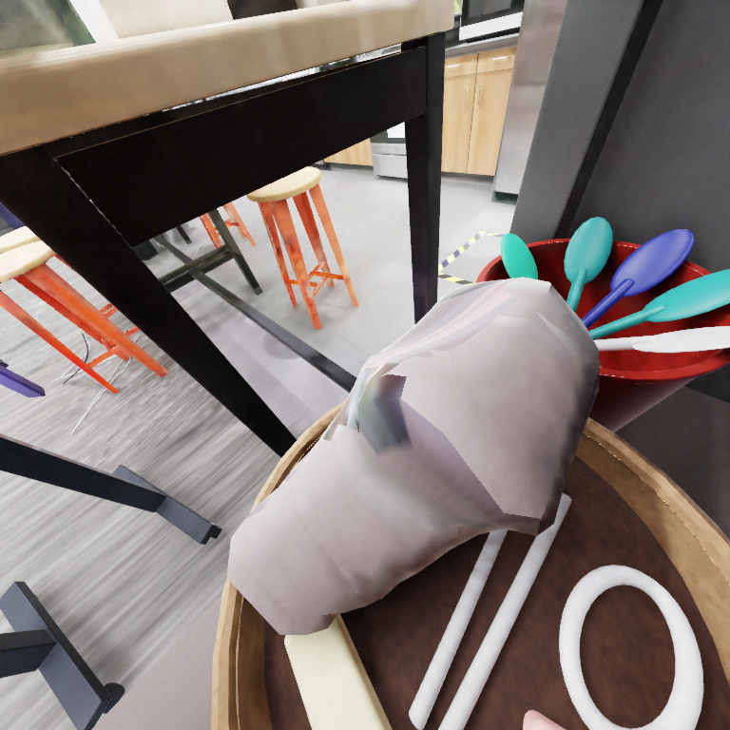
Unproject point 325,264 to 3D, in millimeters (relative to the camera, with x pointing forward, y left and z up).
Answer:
(1663, 246, 626)

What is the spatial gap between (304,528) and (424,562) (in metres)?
0.034

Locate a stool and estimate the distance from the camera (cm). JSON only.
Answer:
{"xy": [35, 256], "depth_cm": 104.1}

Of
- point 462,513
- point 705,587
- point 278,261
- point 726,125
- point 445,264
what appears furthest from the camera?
point 445,264

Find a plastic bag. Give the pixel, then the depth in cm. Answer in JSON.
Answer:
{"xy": [388, 509], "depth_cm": 6.8}

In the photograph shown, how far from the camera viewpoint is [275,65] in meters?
0.263

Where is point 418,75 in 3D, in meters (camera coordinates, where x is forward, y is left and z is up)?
(0.398, -0.080, 0.432)

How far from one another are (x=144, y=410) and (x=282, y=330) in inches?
38.04

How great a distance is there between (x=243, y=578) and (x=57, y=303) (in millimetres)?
1985

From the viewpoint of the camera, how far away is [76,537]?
3.320 feet

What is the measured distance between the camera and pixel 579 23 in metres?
0.120

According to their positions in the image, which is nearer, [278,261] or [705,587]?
[705,587]

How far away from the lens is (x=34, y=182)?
0.202m

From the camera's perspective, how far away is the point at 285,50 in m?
0.264

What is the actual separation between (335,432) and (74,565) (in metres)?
1.515

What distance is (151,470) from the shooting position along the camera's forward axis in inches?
44.96

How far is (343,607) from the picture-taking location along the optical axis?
7.1 centimetres

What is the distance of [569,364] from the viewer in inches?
2.66
